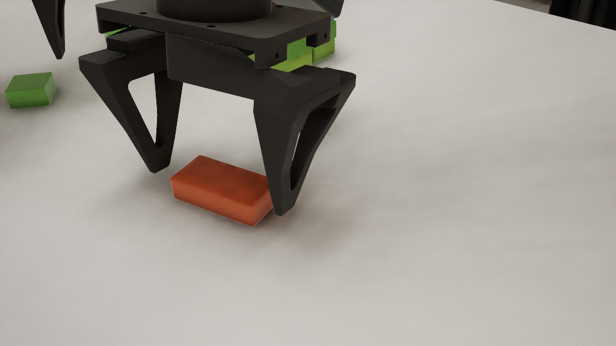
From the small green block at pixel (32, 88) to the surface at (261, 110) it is 269 millimeters.
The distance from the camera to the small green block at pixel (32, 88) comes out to 451 millimeters.
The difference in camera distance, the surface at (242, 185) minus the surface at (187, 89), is -130 millimeters.
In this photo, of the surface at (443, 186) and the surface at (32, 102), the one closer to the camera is the surface at (443, 186).
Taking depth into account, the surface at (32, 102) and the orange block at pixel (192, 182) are 190 millimeters apart.
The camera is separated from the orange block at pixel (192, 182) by 347 millimeters.
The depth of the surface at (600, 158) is 377 millimeters.
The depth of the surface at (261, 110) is 262 millimeters.
